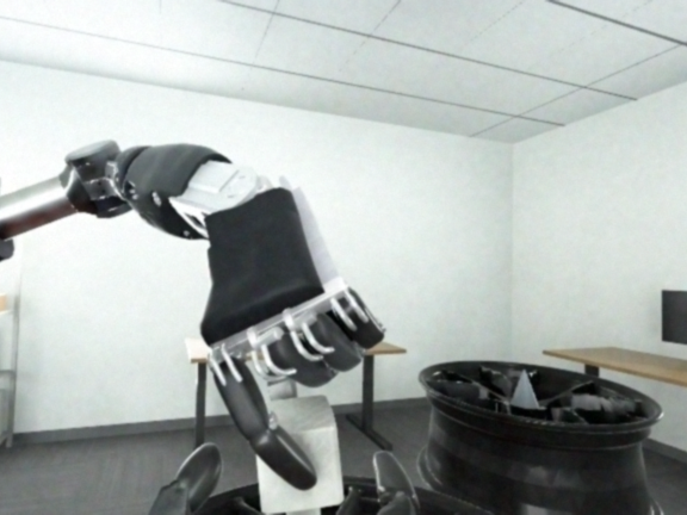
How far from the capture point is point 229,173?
0.875 ft

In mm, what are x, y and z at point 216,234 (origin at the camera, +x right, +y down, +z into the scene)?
(-75, -14, 219)

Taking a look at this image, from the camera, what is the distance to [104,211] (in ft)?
1.383

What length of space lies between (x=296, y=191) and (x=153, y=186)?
148 millimetres

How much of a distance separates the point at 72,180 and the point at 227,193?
266mm

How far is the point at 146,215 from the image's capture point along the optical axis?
1.129 ft

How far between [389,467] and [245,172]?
19.6cm

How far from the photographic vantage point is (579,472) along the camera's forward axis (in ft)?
2.348

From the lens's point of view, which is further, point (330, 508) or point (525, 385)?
point (525, 385)

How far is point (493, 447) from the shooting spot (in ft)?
2.487

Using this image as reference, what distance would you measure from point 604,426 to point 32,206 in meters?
0.875

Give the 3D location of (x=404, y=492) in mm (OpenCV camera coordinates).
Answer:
(23, 94, 161)

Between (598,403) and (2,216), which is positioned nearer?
(2,216)

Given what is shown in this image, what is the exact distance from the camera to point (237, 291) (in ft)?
0.597

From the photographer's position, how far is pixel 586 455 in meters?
0.719

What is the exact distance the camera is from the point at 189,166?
294mm

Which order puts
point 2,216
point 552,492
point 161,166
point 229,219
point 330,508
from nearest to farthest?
1. point 229,219
2. point 161,166
3. point 2,216
4. point 330,508
5. point 552,492

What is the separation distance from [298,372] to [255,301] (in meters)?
0.037

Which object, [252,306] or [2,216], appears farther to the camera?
[2,216]

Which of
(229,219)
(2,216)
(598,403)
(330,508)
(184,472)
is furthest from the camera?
(598,403)

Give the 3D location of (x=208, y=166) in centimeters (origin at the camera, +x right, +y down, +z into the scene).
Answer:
(-10.6, -7.1, 29.0)

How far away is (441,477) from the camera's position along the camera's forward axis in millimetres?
835
